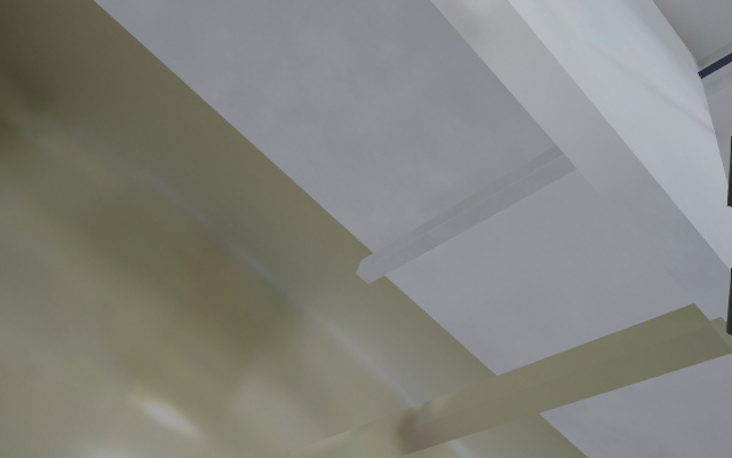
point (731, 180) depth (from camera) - 17.6 centimetres
